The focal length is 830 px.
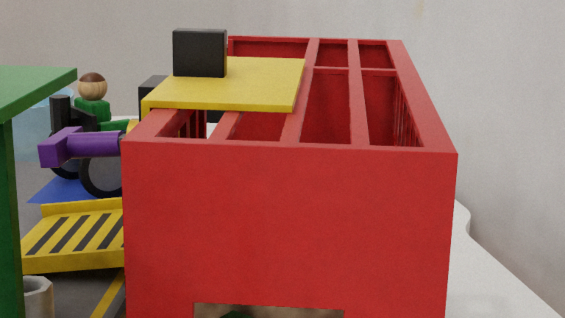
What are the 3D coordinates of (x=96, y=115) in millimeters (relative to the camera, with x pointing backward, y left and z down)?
(-579, 131, -31)

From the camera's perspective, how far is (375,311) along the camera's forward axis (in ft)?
0.890

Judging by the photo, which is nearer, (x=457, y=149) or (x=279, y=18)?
(x=457, y=149)

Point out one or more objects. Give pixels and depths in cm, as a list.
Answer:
- purple t-shaped toy (73, 149): 40.5 cm

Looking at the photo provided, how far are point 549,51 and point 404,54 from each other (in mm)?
177

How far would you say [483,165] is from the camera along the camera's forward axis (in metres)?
0.685

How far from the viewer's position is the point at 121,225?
0.502m

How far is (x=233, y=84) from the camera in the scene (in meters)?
0.337

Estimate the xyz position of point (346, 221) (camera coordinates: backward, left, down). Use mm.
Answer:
(-264, -20, 20)

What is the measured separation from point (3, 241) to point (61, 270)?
0.421ft

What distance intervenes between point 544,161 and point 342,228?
36.4cm

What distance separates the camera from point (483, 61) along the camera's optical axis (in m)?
0.679

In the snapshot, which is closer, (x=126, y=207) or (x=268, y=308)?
(x=126, y=207)

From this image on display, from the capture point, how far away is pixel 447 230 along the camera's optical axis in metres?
0.262

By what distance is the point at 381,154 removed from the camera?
0.257 metres

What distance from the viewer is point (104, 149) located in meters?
0.403

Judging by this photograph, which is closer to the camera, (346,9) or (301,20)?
(346,9)

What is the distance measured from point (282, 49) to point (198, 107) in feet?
0.698
